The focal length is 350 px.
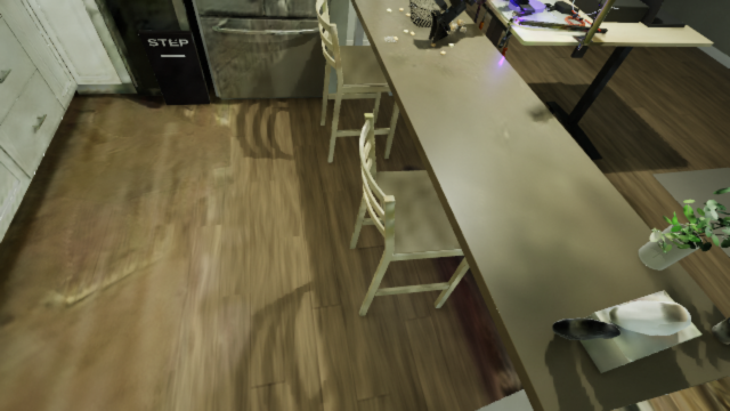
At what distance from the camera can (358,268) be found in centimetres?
195.7

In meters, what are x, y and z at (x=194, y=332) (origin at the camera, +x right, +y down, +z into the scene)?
(-0.808, 0.603, 1.653)

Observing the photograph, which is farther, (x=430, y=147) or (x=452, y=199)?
(x=430, y=147)

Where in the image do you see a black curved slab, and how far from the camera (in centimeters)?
[594, 327], 74.4 centimeters

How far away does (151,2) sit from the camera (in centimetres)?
216.4

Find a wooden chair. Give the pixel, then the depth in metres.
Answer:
[400, 211], 1.447 metres

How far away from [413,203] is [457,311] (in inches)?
29.48

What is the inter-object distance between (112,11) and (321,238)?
1.91 metres

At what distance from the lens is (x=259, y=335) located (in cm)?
167.9

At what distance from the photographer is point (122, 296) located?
1.72 metres

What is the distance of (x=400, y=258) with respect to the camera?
136.3cm

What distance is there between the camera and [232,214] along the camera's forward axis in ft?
6.86

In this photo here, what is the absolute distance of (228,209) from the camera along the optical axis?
6.916 ft

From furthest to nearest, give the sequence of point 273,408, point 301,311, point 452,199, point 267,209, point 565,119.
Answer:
point 565,119 > point 267,209 > point 301,311 > point 273,408 > point 452,199

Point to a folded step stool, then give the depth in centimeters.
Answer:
[171, 48], 231.2 centimeters

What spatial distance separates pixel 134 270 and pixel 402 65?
1.69m

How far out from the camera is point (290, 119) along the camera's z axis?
105.72 inches

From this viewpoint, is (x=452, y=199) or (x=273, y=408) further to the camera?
(x=273, y=408)

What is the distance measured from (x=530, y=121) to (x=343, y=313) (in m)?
1.25

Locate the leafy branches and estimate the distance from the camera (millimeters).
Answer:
(684, 236), 879 millimeters

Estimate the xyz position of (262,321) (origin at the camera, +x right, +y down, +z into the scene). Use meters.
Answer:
(-0.504, 0.571, 1.721)
